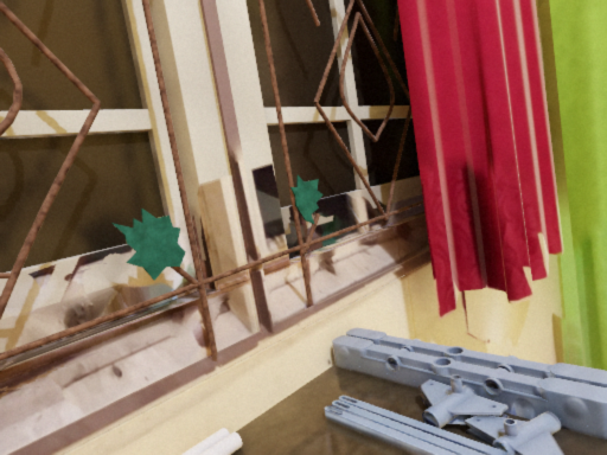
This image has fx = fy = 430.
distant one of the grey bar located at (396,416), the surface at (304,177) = The surface at (304,177)
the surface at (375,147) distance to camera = 41 inches
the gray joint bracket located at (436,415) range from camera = 22 inches
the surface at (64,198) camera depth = 22 inches
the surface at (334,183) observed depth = 37 inches
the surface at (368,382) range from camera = 28 inches
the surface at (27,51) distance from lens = 21 inches
